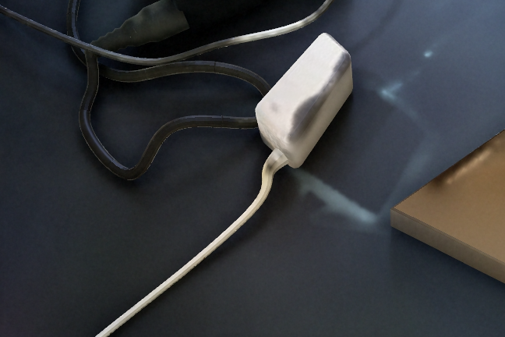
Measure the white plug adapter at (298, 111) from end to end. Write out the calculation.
Real size ~ 6.1 cm
Edges: (268, 146), (350, 55)
Apparent size = sqrt((350 - 268)**2 + (146 - 55)**2) = 122 px
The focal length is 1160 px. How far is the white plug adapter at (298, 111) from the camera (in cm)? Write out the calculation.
Depth = focal length * real size / apparent size = 1160 * 6.1 / 122 = 58.0 cm
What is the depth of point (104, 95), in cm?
61.6
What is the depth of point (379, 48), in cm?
61.5
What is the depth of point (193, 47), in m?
0.625
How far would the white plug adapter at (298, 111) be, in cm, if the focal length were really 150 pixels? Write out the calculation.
Depth = focal length * real size / apparent size = 150 * 6.1 / 122 = 7.5 cm
